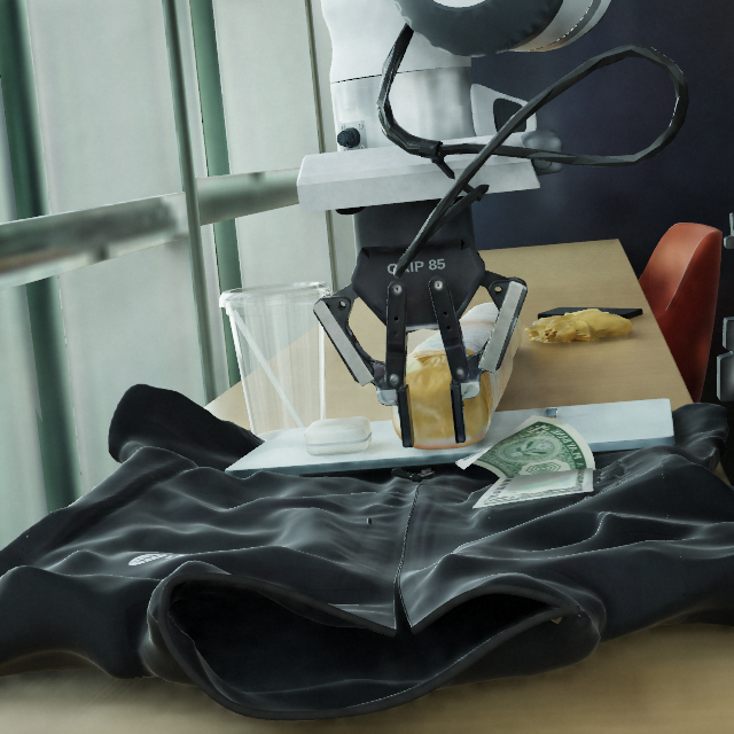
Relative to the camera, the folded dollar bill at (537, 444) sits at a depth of 39.4 inches.
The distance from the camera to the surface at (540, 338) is 76.0 inches.
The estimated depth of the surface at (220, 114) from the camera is 110.0 inches.
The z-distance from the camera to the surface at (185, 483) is 41.0 inches.
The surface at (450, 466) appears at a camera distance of 44.2 inches.
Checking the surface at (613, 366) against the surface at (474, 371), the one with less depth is the surface at (474, 371).
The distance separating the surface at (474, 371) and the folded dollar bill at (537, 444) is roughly 3.2 inches.
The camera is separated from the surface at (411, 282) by 41.4 inches.
